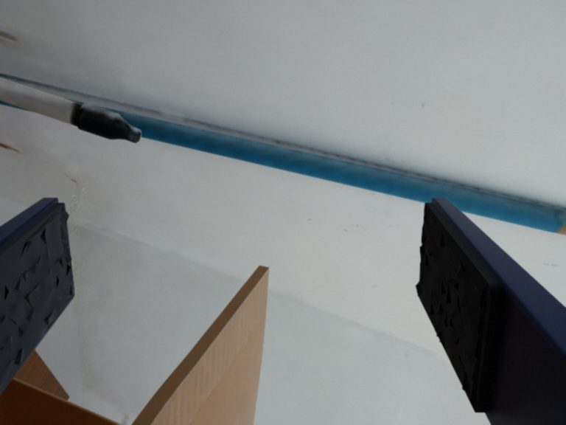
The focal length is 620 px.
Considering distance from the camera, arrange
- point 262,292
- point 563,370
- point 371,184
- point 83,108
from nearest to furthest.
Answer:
1. point 563,370
2. point 262,292
3. point 83,108
4. point 371,184

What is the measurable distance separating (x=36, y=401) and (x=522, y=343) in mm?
382

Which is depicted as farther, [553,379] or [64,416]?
[64,416]

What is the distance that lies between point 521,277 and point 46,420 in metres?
0.36

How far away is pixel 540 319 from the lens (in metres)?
0.09

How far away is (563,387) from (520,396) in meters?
0.02

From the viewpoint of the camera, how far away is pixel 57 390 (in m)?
0.79

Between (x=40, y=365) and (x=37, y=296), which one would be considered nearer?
(x=37, y=296)

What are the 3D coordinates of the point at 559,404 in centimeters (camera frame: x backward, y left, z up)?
(-8.2, -3.7, -2.5)

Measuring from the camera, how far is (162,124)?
66.2 cm

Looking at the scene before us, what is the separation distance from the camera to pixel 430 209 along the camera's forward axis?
146 millimetres

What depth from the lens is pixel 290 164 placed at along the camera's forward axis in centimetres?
62.7

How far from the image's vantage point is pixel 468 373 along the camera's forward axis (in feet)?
0.38

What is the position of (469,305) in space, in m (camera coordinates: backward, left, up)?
(-0.115, -0.035, -0.017)

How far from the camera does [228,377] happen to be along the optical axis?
29.1 cm

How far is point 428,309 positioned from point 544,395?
5.9 centimetres

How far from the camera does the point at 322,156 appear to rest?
62.7cm
